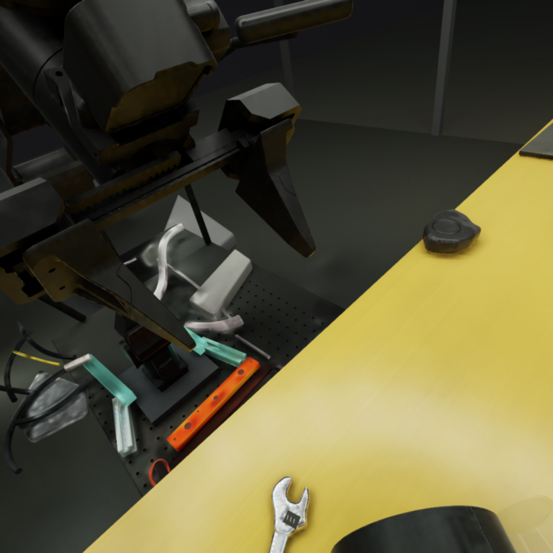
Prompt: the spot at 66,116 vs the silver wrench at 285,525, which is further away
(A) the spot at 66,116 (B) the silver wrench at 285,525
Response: (B) the silver wrench at 285,525

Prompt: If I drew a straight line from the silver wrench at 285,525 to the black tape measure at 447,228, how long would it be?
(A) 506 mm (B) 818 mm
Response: (A) 506 mm

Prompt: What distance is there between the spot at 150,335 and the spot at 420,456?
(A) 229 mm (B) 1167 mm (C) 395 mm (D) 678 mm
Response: (C) 395 mm

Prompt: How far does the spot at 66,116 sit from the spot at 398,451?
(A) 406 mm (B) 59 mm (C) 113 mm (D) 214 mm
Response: (A) 406 mm

